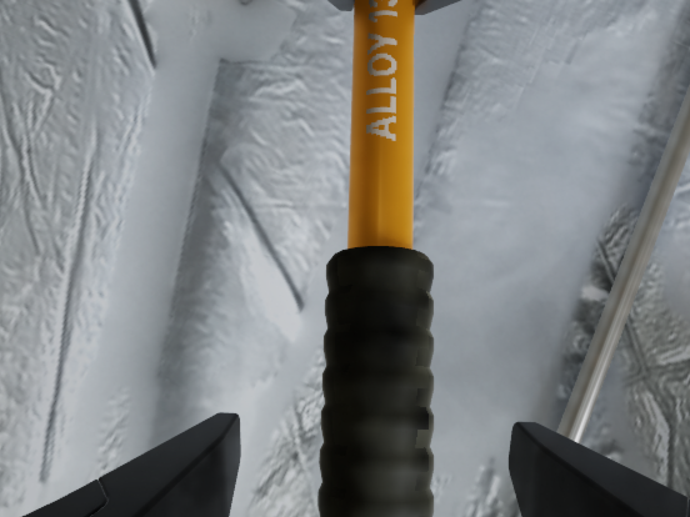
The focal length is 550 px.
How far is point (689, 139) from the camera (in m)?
0.283
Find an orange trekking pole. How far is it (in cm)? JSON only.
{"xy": [358, 482], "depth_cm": 11.7}
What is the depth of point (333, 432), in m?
0.123
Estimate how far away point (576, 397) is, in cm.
26.2
